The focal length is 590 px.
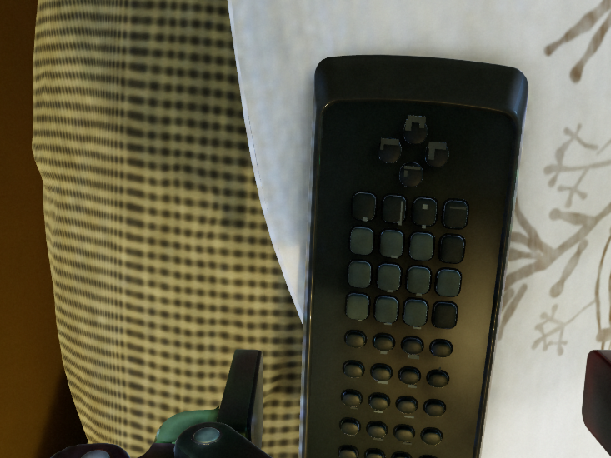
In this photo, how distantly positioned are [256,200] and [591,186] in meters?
0.113

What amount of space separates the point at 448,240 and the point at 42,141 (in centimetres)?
18.1

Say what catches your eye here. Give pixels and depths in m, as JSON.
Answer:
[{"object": "black remote", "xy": [400, 307], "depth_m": 0.153}]

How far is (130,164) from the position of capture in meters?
0.220

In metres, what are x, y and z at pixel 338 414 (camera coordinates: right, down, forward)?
(0.009, 0.052, 0.165)

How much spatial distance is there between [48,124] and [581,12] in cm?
20.0

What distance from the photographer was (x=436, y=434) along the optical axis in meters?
0.160

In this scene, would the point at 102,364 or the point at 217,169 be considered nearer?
the point at 217,169

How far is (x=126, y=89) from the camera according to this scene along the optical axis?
0.216 m

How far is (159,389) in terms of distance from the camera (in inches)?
9.27

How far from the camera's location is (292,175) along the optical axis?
16.4 centimetres

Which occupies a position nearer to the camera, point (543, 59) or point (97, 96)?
point (543, 59)

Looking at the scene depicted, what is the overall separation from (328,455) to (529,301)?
2.91 inches

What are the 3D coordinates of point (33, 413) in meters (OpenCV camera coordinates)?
(-0.308, 0.210, 0.678)

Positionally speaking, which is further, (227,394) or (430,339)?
(430,339)

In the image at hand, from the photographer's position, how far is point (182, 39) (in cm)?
20.8

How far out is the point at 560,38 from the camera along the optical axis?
0.490 feet

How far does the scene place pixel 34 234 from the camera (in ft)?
2.119
